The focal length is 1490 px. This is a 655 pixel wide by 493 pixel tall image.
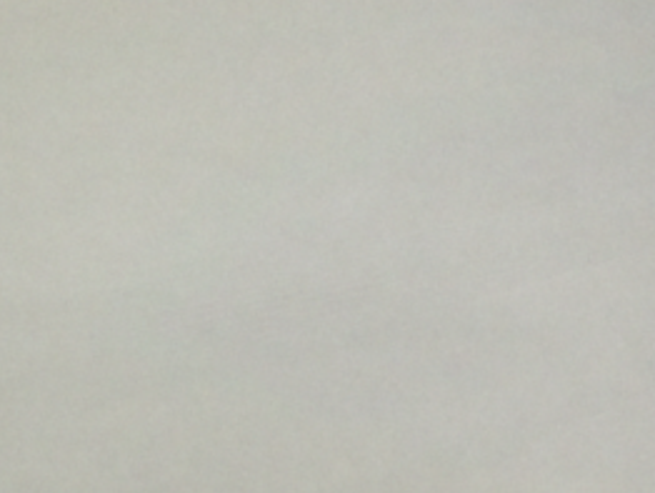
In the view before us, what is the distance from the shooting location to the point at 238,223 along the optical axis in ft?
1.302

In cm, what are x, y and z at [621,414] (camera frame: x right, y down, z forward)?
(6.5, 3.7, 33.8)

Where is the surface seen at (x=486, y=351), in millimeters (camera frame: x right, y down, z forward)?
(37, 25, 355)

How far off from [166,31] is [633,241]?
179mm

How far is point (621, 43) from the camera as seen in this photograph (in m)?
0.508

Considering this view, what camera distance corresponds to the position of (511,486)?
314 millimetres

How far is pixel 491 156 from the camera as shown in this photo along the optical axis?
0.437 m

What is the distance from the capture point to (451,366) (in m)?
0.349

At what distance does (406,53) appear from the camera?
49.3 centimetres

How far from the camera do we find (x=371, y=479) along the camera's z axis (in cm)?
31.3

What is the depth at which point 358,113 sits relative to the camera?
1.493 feet

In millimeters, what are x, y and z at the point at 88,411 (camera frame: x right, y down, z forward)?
(-53, 36, 325)

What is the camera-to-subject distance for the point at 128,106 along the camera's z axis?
1.479ft
